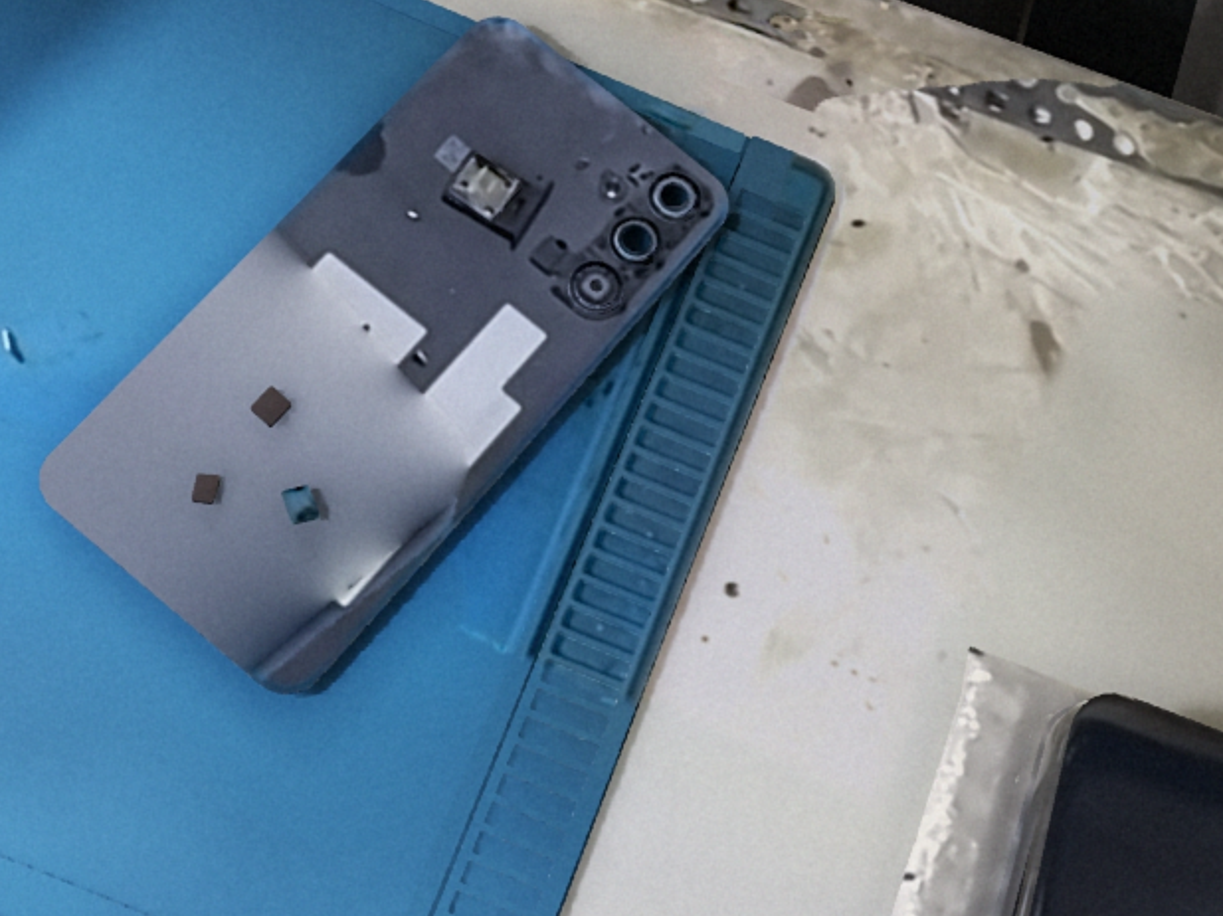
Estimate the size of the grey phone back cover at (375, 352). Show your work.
Actual span ≈ 15.1 cm
Opposite edges: (156, 597), (610, 92)
Apparent span = sqrt((610 - 156)^2 + (597 - 92)^2) = 679 px
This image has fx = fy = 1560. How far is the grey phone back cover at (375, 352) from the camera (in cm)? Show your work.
Depth = focal length * actual span / apparent span = 1560 * 15.1 / 679 = 34.7 cm
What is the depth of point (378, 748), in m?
0.315
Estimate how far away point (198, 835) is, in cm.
30.7
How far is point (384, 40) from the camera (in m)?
0.352
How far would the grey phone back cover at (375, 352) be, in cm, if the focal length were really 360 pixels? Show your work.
Depth = focal length * actual span / apparent span = 360 * 15.1 / 679 = 8.0 cm
